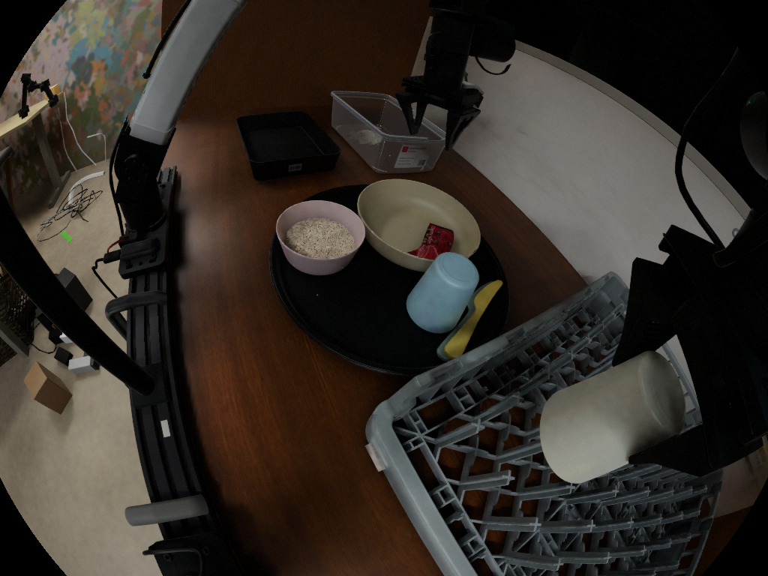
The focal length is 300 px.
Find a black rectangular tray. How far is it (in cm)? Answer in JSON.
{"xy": [292, 150], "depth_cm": 58.8}
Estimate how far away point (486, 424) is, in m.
0.30
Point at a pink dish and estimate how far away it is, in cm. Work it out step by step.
Location: (328, 207)
Opposite edges: (278, 237), (364, 237)
Span in pixels = 364 - 278 = 86 px
True span ≈ 11.6 cm
Depth = focal length · true span / span in pixels = 300 · 11.6 / 86 = 40.5 cm
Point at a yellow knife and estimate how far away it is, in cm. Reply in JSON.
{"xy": [459, 340], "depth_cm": 35.7}
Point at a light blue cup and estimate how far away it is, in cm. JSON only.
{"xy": [453, 274], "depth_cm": 32.4}
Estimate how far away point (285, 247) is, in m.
0.34
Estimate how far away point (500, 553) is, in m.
0.21
